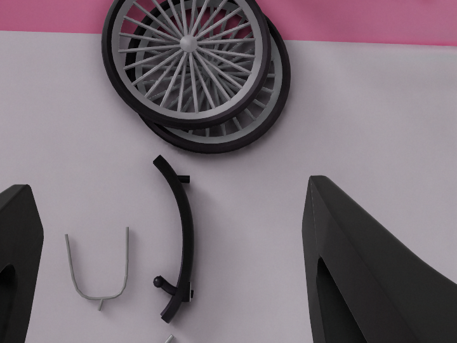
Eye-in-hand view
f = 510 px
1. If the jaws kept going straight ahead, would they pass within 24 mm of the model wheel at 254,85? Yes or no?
No
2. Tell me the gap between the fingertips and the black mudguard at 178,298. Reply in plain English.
The distance from the fingertips to the black mudguard at 178,298 is 110 mm.
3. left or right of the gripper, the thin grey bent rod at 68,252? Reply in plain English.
The thin grey bent rod at 68,252 lies to the gripper's left.
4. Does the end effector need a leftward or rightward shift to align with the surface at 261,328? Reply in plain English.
With respect to the fingers, the surface at 261,328 is located on the right.
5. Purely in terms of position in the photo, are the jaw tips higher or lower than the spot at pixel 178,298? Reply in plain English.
The jaw tips are higher in the photo.
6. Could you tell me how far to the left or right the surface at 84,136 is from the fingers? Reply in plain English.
The off-center distance of the surface at 84,136 from the gripper centerline is 44 mm left.
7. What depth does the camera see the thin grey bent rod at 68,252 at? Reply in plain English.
From the lens, the thin grey bent rod at 68,252 is about 200 mm away.
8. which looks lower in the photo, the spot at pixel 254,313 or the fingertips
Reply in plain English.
In the photo, the spot at pixel 254,313 appears lower than the fingertips.
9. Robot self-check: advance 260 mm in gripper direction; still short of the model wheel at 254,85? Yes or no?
No
